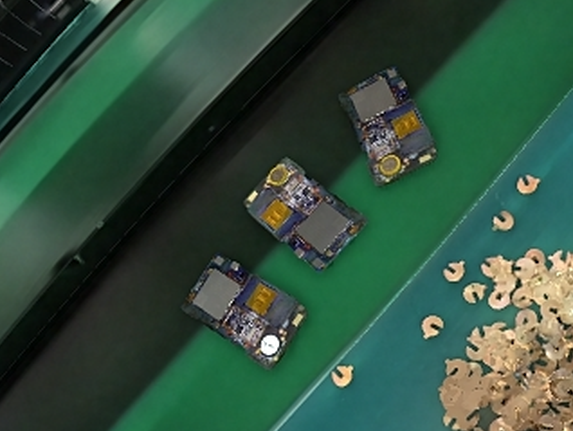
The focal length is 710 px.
How much is the distance from the spot at (166,361) to the long green strip at (521,2)? Measure in centimeters.
=> 52.1 cm.
What is the direct line distance between the spot at (177,251) and the spot at (409,71)? Measure in centimeters.
=> 31.0 cm.
What depth does the camera see the spot at (166,361) at? Measure in centimeters.
=> 69.5 cm.
I need to know which of the spot at (314,42) and the dark circuit board at (256,325) is farther from the camera.
=> The spot at (314,42).
Please compute the straight-line distance between the spot at (314,42) and the dark circuit board at (256,325). Measure in centimeters.
=> 33.5 cm.
